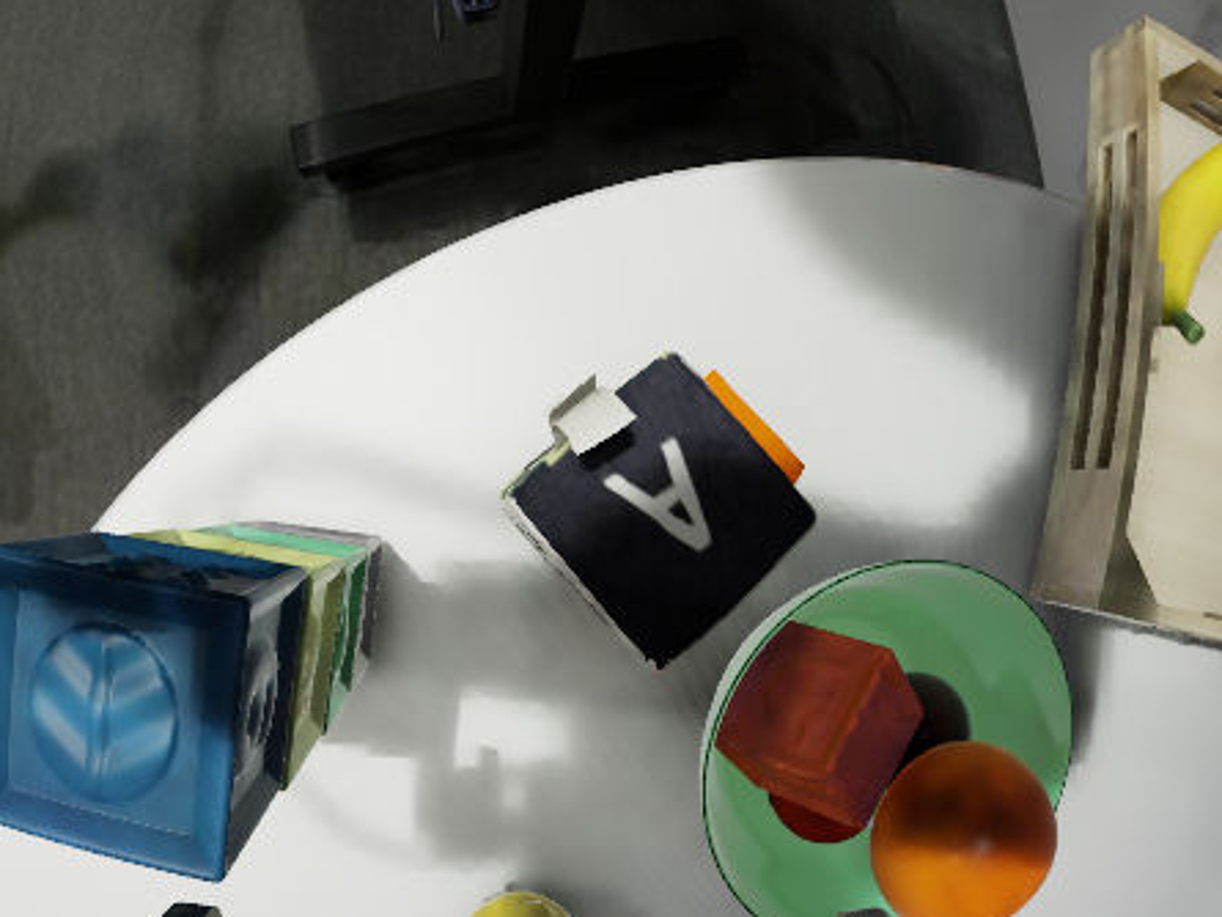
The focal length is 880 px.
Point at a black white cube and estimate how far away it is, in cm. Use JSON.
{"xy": [624, 492], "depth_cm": 28.2}
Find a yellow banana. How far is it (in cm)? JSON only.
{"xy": [1198, 190], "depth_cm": 35.3}
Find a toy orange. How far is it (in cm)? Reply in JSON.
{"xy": [957, 860], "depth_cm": 24.8}
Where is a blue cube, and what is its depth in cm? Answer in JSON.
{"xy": [144, 660], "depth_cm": 14.2}
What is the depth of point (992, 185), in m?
0.383
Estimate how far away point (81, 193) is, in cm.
108.4
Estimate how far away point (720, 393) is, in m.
0.291
